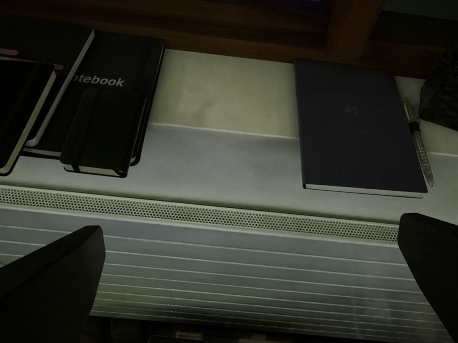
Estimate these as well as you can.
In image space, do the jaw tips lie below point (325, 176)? Yes
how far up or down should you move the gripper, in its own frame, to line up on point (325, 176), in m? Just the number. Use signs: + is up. -0.091
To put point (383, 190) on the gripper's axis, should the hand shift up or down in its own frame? down
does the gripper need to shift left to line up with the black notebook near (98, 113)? Yes
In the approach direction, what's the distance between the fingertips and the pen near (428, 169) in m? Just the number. 0.310
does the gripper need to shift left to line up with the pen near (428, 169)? No
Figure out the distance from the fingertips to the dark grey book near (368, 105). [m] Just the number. 0.432
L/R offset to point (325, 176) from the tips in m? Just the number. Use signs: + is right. 0.114
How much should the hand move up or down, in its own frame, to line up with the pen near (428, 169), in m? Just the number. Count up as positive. -0.091
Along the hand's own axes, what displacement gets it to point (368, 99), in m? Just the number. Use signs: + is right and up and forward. (0.194, -0.021, 0.395)
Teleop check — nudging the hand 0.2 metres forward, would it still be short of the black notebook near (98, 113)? Yes
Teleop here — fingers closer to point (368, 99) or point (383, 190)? point (383, 190)
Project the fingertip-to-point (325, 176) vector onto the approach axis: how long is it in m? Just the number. 0.295
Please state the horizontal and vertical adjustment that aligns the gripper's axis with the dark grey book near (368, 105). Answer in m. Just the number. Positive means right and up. (0.191, -0.027)
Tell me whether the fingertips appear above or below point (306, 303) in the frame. Above
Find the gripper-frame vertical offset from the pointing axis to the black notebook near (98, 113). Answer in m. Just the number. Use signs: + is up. -0.023
